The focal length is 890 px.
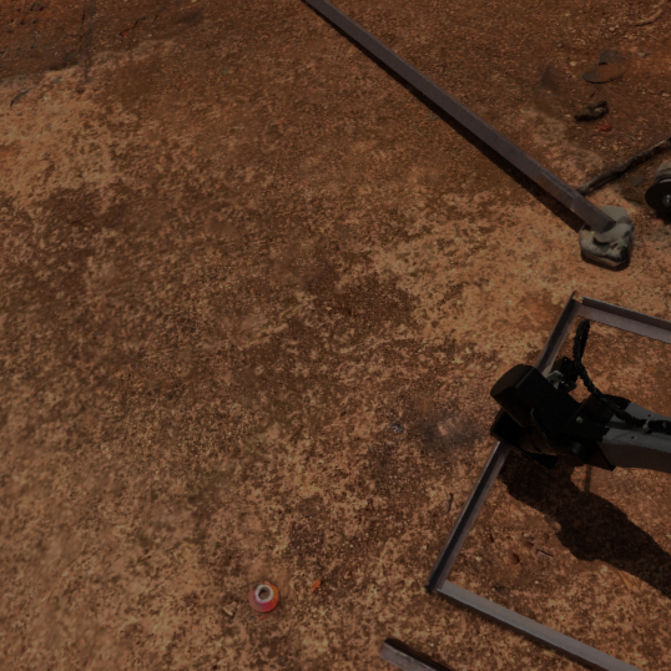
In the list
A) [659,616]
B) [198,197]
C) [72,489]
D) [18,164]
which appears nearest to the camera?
[659,616]

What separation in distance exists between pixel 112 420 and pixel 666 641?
0.902 metres

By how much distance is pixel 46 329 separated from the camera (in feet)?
5.345

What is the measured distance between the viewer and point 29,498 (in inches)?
56.30

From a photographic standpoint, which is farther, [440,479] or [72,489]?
[72,489]

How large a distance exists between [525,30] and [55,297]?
1061 millimetres

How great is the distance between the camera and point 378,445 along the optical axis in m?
1.368

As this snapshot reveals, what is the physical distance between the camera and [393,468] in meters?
1.342

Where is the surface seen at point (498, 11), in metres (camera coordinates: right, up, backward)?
(0.327, 0.656, -1.878)

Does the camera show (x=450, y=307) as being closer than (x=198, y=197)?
Yes

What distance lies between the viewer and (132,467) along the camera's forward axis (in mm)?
1427

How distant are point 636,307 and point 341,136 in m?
0.666

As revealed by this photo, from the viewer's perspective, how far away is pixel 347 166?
171.5cm

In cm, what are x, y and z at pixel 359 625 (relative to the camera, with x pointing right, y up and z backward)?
(3.3, -40.1, -121.6)

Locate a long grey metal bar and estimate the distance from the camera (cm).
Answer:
(443, 100), 171.0 cm

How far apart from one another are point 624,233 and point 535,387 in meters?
0.473

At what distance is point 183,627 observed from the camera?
125.8 cm

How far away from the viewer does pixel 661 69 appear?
1.699 meters
